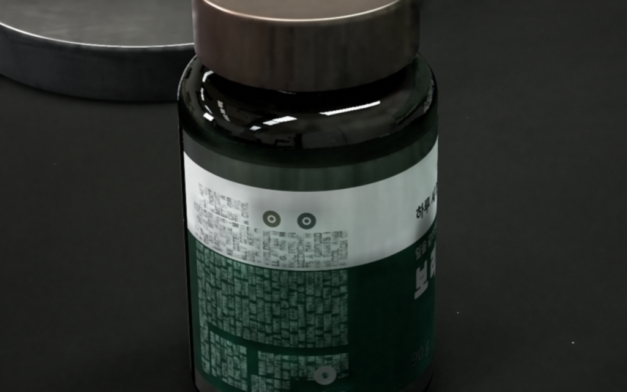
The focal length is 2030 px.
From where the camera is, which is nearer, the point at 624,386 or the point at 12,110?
the point at 624,386

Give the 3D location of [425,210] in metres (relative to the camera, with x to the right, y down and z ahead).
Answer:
(0.027, 0.004, 0.495)

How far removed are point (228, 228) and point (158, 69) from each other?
0.203 metres

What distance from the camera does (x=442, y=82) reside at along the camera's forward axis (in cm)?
69.7

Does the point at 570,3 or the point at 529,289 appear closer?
the point at 529,289

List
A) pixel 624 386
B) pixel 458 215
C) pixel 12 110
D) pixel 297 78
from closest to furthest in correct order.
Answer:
pixel 297 78, pixel 624 386, pixel 458 215, pixel 12 110

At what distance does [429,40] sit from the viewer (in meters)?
0.728

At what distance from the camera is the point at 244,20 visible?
0.461m

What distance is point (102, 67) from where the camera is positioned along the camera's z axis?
26.80 inches

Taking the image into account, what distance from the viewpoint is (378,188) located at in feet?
1.568

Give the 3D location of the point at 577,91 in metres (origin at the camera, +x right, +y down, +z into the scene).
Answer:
(0.089, -0.035, 0.689)

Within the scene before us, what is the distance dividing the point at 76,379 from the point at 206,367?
45 millimetres

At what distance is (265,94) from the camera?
0.474 metres

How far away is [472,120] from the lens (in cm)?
67.1

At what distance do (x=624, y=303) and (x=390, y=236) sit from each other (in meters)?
0.110

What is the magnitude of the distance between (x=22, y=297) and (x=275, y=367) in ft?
0.357

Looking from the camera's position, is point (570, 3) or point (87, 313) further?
point (570, 3)

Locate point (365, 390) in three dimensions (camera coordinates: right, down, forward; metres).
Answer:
(0.013, 0.048, 0.503)

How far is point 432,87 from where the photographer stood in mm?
489

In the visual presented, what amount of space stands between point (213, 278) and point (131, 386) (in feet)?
0.183

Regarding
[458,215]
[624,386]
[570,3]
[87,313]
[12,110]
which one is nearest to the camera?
[624,386]

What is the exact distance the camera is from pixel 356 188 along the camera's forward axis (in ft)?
1.558

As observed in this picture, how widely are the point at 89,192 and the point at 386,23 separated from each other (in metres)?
0.191
